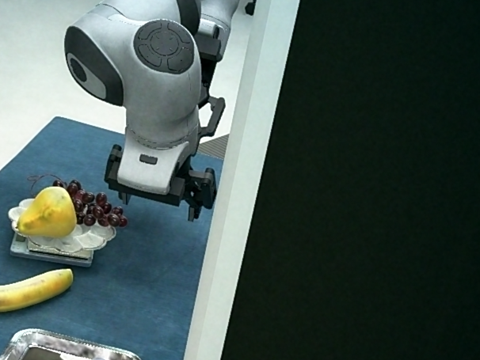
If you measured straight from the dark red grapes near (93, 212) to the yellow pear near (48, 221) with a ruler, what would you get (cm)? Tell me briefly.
Somewhere around 10 centimetres.
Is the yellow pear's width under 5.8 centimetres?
Nope.
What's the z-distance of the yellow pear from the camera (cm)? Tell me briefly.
Approximately 180 centimetres.
